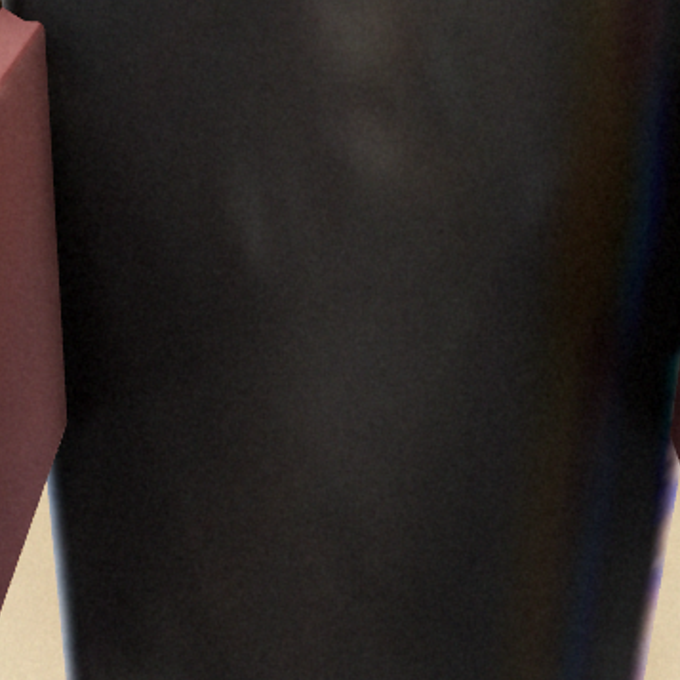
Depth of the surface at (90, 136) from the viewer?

The surface at (90, 136) lies at roughly 5.5 cm from the camera.

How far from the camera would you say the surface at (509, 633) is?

The surface at (509, 633) is at a depth of 6.6 cm.

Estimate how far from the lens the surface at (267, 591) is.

The surface at (267, 591) has a depth from the camera of 6.6 cm.

